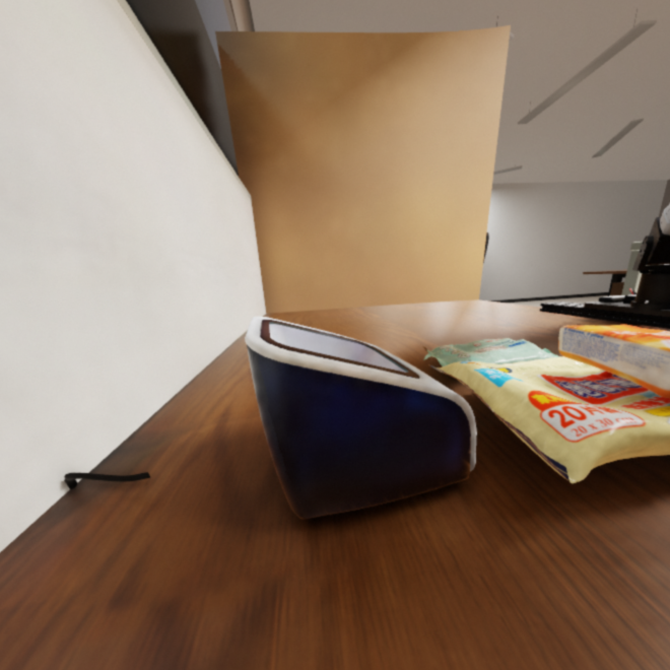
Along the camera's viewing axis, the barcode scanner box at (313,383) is ten centimetres out.
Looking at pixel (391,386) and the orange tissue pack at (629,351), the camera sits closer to pixel (391,386).
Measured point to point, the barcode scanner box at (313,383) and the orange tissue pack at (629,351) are eighteen centimetres apart.
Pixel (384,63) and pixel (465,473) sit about one hundred nine centimetres from each other.
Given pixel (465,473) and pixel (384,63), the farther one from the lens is pixel (384,63).
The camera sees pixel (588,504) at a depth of twelve centimetres.
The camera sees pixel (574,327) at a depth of eighteen centimetres.
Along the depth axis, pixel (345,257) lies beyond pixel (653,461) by seventy-five centimetres.
